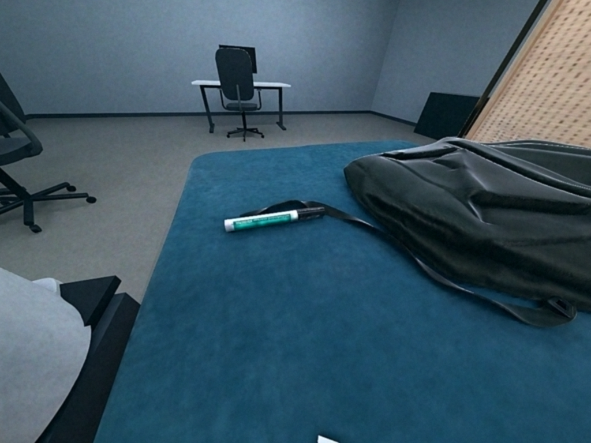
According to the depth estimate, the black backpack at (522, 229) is 18.7 centimeters from the camera.
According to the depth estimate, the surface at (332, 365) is 13.6 centimeters from the camera.
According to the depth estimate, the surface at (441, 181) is 24.5 centimeters from the camera.
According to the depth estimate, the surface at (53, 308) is 13.5 centimeters from the camera.
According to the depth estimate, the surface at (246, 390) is 12.4 centimeters from the camera.
